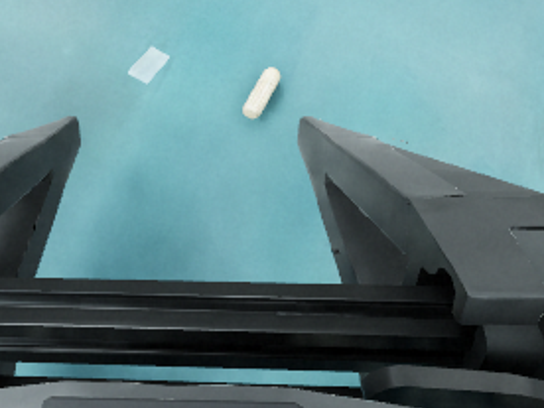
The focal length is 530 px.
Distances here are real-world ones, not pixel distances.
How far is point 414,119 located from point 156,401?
212 mm

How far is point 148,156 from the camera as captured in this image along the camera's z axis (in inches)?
7.82

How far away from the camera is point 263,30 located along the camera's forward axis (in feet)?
0.773

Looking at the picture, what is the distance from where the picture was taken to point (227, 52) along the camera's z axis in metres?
0.226

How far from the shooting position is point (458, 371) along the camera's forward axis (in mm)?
81

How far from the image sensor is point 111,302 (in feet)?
0.299

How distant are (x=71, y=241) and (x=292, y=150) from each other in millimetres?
95

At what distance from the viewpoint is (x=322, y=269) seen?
0.687 feet

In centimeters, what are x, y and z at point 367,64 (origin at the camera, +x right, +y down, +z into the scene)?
(4.1, -6.7, 24.9)

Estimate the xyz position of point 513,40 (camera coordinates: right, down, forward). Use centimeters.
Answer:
(11.7, -8.5, 28.4)

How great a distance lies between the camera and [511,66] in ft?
0.909

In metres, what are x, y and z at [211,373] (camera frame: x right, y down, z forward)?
(-0.023, 0.054, 0.184)

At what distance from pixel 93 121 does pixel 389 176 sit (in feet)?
0.417

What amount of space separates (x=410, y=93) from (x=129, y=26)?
5.16 inches

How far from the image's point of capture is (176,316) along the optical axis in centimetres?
8.8

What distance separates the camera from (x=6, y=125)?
0.182 metres
